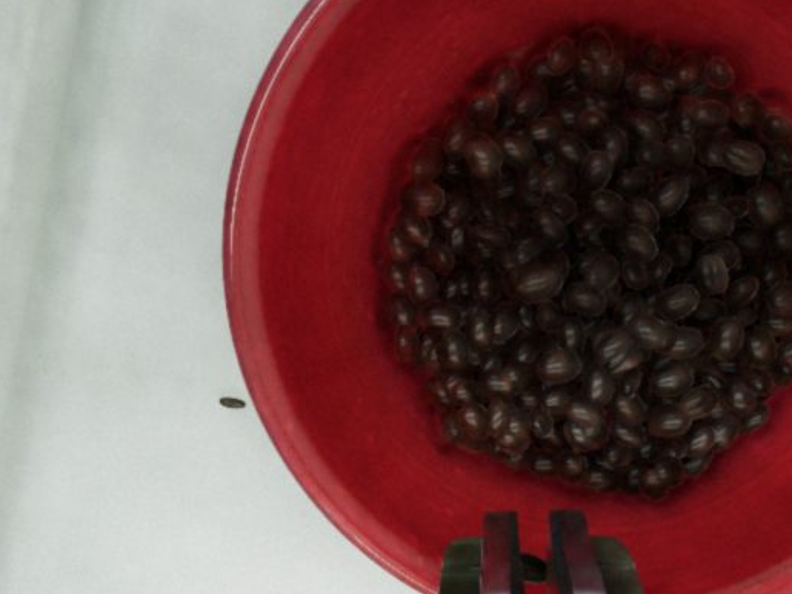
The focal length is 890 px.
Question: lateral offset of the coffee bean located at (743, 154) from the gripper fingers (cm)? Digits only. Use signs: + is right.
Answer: 5.1

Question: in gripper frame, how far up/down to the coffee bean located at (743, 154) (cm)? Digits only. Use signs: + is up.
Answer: 7.5

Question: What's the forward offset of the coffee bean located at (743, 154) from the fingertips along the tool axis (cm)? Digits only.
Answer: 6.0

